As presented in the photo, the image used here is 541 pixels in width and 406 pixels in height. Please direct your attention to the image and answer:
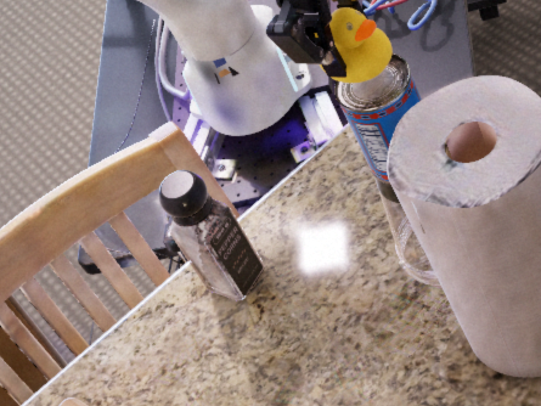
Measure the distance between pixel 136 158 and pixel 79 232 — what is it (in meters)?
0.116

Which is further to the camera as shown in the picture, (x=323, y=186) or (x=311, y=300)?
(x=323, y=186)

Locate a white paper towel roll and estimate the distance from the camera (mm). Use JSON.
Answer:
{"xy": [479, 215], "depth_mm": 1180}

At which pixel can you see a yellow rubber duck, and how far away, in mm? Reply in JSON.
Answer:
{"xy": [368, 49], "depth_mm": 1277}

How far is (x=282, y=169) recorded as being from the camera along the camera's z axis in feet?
6.483

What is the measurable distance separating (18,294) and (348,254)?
1.647 m

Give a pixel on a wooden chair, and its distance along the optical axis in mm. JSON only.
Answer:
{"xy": [43, 221], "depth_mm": 1668}

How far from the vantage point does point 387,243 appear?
5.075ft

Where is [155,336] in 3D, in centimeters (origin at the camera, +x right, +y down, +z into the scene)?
(-13.1, 15.1, 158.2)

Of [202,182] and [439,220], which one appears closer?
[439,220]

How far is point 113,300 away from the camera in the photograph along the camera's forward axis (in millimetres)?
2957

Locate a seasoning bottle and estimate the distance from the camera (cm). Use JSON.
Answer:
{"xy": [223, 247], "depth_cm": 151.1}

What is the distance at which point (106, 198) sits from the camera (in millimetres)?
1686

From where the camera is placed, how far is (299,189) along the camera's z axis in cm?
164.4

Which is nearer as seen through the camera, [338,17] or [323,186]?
[338,17]

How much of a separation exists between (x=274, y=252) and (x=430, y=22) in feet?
2.049

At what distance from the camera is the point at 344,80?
4.229 feet

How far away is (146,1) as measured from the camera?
1.797 m

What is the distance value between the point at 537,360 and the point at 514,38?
176.5cm

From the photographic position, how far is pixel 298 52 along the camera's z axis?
1229 mm

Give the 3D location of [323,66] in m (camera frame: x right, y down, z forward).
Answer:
(0.049, -0.125, 1.284)
